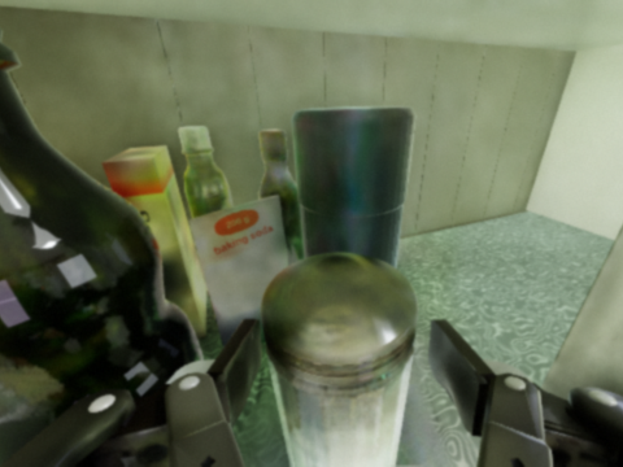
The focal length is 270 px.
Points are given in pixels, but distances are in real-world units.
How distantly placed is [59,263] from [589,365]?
0.142 meters

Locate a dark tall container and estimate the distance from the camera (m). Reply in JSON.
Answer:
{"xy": [361, 210], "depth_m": 0.175}

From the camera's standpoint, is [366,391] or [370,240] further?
[370,240]

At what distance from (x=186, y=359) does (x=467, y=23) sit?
0.367 m

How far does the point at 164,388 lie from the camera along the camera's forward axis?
3.28 inches

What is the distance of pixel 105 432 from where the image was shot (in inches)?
2.62

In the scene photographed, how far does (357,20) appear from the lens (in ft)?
0.822

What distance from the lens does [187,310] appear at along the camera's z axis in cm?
26.0

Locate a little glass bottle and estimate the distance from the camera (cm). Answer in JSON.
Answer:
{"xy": [205, 190], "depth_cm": 25.6}

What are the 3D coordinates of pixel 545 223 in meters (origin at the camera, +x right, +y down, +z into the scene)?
(0.437, -0.018, 0.452)

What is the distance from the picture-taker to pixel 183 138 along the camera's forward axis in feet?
0.799

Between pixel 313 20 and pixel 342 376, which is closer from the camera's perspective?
pixel 342 376

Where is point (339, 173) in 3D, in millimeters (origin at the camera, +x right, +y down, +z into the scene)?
(19, -38, 166)

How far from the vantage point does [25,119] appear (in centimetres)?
7.2

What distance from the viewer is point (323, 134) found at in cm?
16.0

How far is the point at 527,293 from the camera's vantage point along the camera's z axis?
292mm

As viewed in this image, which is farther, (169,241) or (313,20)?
(313,20)

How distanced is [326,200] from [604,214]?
52.0 centimetres

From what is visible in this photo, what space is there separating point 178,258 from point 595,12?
0.431m
